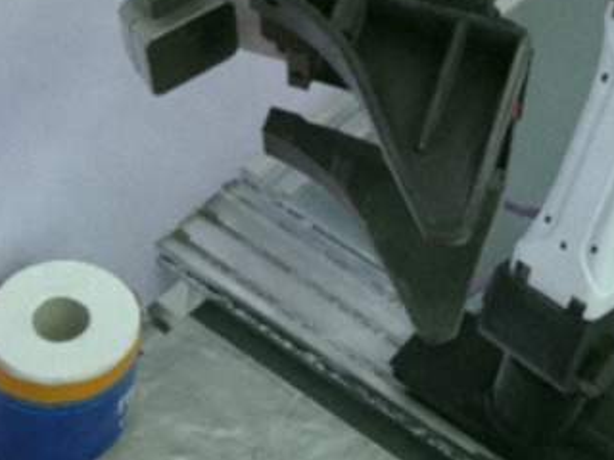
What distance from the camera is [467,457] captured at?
1.27 m

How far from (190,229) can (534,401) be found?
0.996ft

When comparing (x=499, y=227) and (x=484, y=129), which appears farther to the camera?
(x=499, y=227)

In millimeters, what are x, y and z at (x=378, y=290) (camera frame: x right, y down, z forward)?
(51, 43, 1370)

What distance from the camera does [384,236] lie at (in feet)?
2.42

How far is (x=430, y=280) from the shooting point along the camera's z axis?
0.73 meters

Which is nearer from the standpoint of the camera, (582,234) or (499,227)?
(582,234)

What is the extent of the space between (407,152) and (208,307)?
0.74 metres

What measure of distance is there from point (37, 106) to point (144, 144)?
14.0cm

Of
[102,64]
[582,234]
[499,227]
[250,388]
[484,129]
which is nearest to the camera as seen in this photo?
[484,129]

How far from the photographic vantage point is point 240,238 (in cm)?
139.1

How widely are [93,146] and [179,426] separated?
0.20 meters

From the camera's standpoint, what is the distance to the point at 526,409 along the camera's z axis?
4.016 feet

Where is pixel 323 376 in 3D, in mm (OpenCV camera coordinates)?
(11, 104, 1354)

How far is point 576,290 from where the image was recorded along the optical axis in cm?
111.9

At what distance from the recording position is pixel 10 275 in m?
1.23

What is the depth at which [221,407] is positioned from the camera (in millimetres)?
1279
